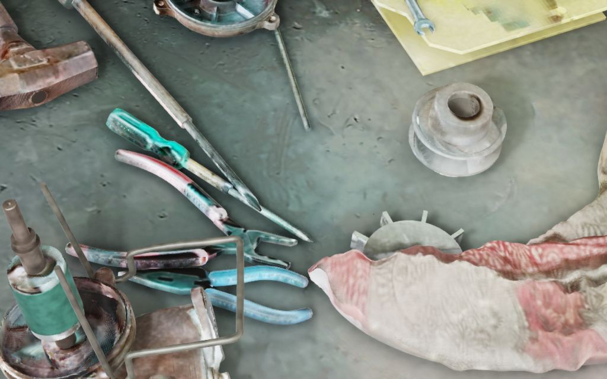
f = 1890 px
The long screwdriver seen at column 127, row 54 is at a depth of 1.77 meters.
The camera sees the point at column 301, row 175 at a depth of 1.72 meters.
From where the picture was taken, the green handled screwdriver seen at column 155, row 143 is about 1.70 meters away.
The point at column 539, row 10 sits 1.82 meters from the camera.
